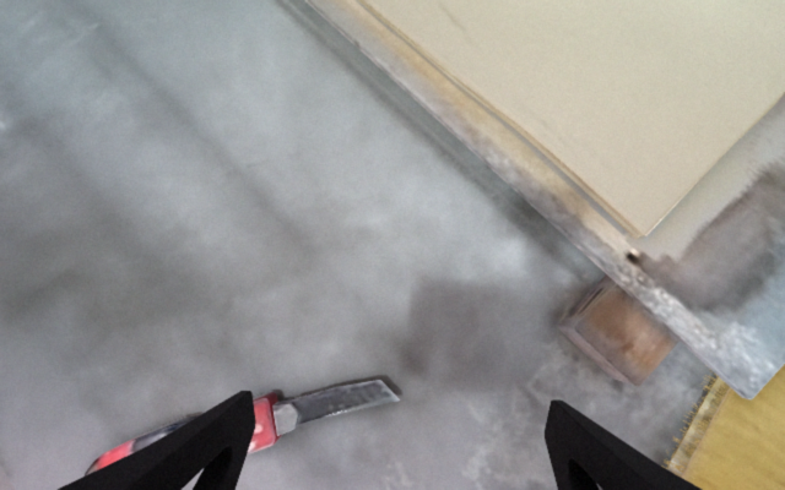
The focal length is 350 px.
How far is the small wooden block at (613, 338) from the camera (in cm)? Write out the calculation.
True size ≈ 5.0 cm
Edge pixels: (593, 361), (643, 307)
Size in the image = √((643 - 593)² + (361 - 307)²) = 74 px
Distance from the camera = focal length · true size / size in the image = 350 · 5.0 / 74 = 23.6 cm
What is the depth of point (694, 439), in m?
0.24
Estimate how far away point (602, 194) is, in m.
0.23
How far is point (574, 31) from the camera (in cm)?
25.0
